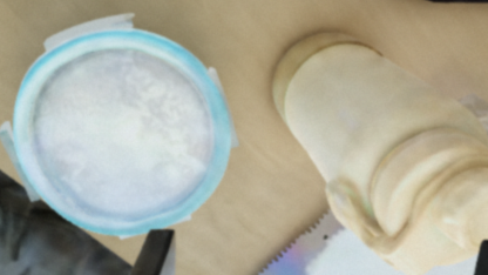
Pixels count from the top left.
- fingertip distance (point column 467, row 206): 11.5 cm
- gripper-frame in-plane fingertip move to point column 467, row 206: 8.2 cm to the right / 1.8 cm down
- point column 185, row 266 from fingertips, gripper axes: 6.9 cm to the left / 18.9 cm down / 34.2 cm forward
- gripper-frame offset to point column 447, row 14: 16.3 cm to the right / 5.6 cm up / 34.0 cm forward
